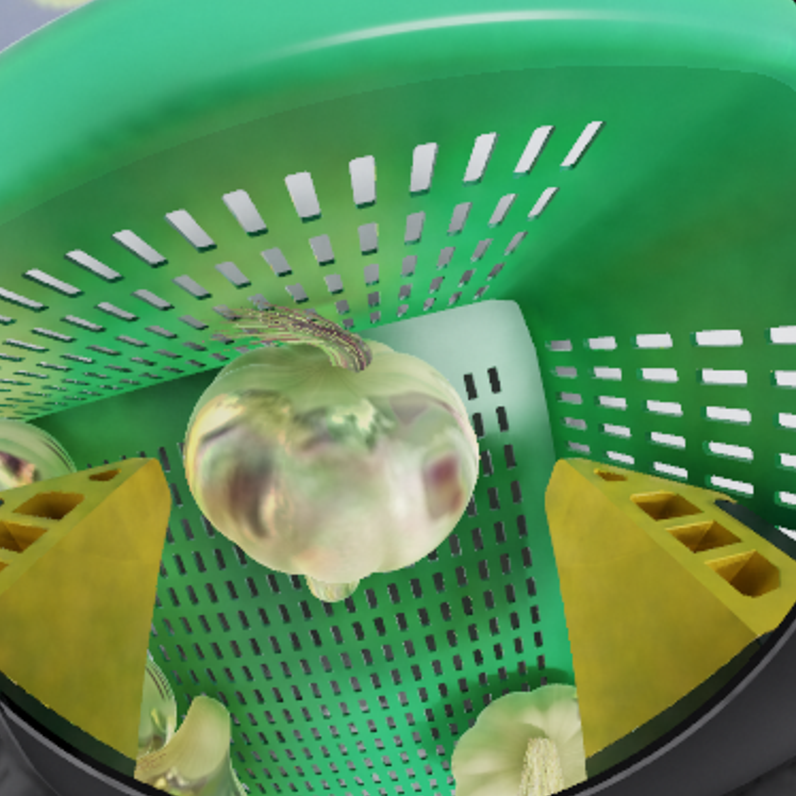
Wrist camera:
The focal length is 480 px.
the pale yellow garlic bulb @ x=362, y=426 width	0.054 m
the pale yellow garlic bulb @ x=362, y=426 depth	0.082 m
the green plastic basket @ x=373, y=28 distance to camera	0.030 m
